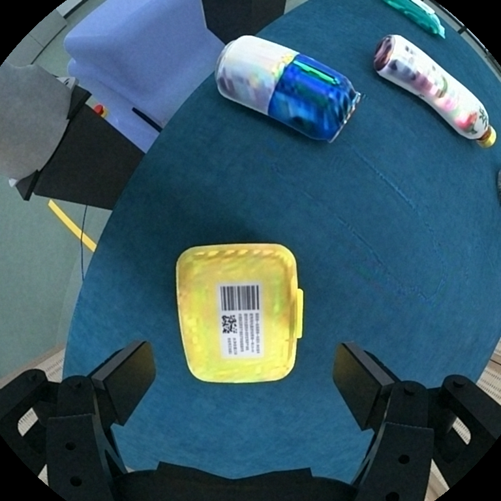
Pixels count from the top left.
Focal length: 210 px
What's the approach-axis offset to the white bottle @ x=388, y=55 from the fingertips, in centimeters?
5.1 cm.
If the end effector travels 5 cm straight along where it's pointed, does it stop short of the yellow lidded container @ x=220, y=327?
no
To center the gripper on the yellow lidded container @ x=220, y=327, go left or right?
Hmm, left.
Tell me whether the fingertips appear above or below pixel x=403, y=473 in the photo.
In the photo, the fingertips are above pixel x=403, y=473.
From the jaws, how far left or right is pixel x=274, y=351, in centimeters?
1.8 cm to the right to line up with pixel x=274, y=351.
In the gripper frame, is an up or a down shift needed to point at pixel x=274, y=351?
In the gripper frame, the vertical direction toward pixel x=274, y=351 is down.
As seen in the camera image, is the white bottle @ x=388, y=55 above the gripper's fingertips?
Yes.
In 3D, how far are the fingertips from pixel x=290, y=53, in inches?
The fingertips are 8.1 in from pixel x=290, y=53.
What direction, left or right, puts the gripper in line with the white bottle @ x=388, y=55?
Right!
